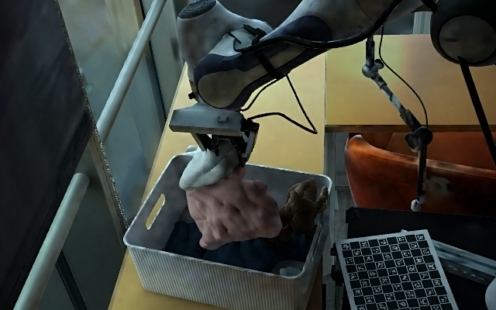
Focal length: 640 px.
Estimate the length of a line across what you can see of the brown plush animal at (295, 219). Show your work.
Physical size ≈ 14.9 cm
Opposite edges: (281, 244), (316, 186)
Size in pixels = √((316 − 281)² + (244 − 186)²) = 68 px
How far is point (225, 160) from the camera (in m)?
1.265
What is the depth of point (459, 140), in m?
2.143
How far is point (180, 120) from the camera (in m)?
1.135
